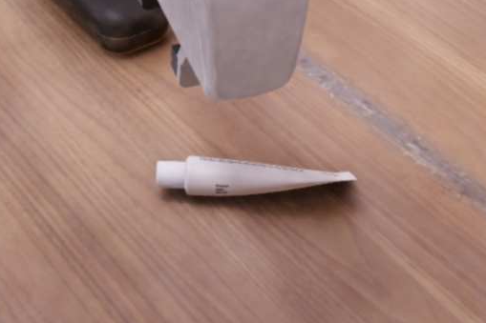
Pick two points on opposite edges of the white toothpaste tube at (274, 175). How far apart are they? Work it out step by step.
Real size ≈ 10.5 cm
Endpoints: (184, 175), (353, 175)
Apparent size = 353 - 184 = 169 px
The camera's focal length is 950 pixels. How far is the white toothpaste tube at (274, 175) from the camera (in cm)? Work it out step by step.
Depth = focal length × real size / apparent size = 950 × 10.5 / 169 = 59.0 cm
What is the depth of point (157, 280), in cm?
54.0
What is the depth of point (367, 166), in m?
0.616
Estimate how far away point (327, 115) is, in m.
0.658
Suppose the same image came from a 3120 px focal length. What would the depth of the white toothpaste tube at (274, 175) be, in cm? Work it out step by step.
Depth = focal length × real size / apparent size = 3120 × 10.5 / 169 = 193.8 cm
